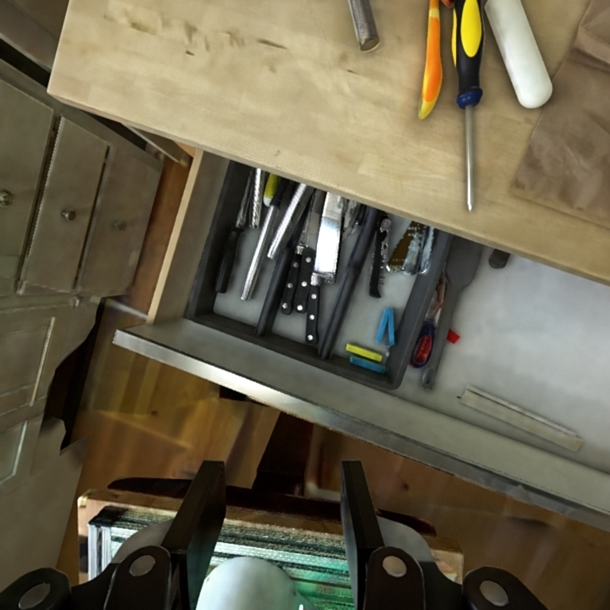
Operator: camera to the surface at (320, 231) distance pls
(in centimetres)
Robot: 53.1 cm.
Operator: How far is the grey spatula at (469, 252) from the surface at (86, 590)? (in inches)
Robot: 22.0 in.
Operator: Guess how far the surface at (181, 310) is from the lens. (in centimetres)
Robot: 57.5 cm.
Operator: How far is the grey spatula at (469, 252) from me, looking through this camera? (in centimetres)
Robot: 52.3 cm.
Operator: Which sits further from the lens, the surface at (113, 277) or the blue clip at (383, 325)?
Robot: The surface at (113, 277).
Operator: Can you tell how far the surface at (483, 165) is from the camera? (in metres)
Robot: 0.342 m.
